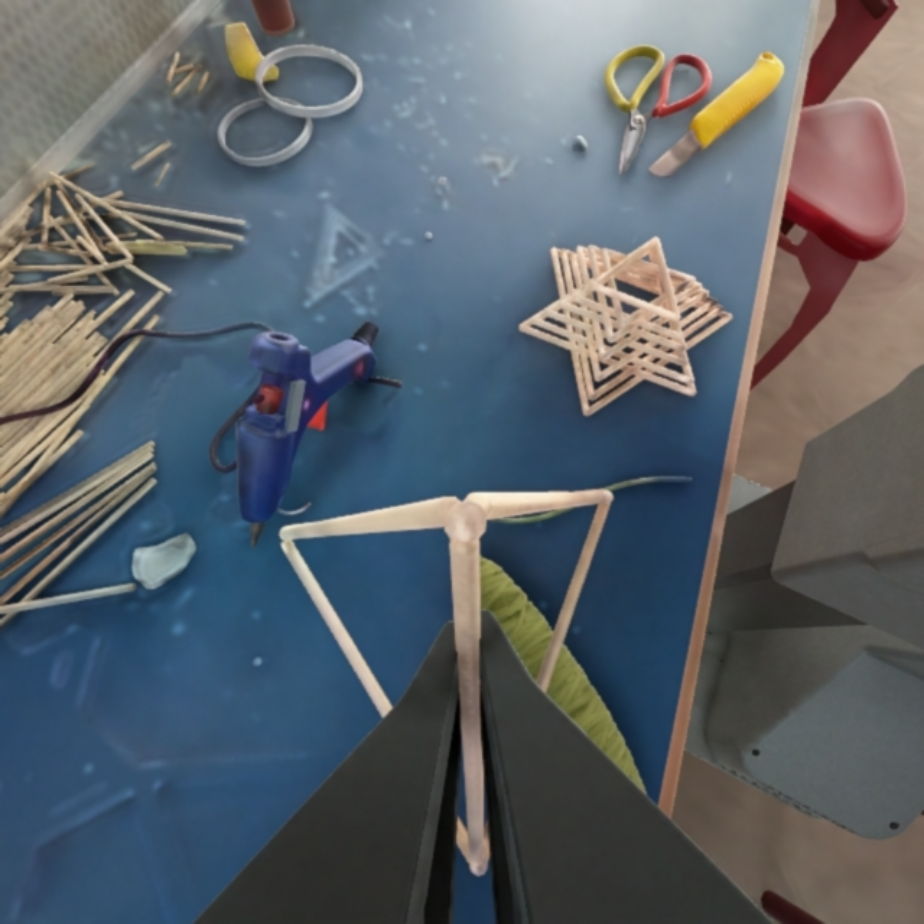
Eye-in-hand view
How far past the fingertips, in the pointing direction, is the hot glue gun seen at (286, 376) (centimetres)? 14.5 cm or so.
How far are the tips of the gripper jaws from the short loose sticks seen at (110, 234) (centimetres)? Around 44.2 cm to the short loose sticks seen at (110, 234).
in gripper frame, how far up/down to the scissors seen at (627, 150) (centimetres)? In the gripper's frame, the vertical correction needed to align with the scissors seen at (627, 150) is 16.7 cm up.
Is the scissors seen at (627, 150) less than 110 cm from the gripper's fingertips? yes
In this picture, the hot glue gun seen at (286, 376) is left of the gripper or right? Pretty sure it's left.
